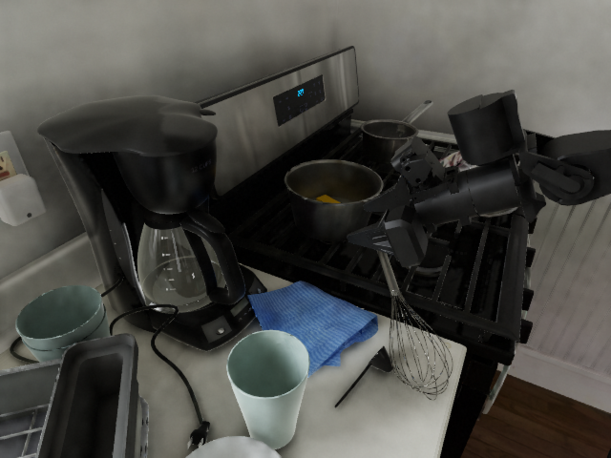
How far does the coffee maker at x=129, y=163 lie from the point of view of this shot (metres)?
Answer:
0.474 meters.
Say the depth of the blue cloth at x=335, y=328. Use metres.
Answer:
0.625 meters.
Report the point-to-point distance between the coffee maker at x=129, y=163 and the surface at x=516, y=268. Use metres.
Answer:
0.654 meters.
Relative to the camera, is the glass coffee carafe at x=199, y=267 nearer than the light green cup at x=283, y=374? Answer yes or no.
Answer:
No.
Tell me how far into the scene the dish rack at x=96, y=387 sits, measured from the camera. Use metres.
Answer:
0.455 meters.
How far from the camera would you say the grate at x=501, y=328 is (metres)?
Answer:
0.591 meters.
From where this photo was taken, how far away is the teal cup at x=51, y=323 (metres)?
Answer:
0.496 meters.
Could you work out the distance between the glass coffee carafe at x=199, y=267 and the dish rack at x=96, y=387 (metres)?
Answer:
0.197 meters.
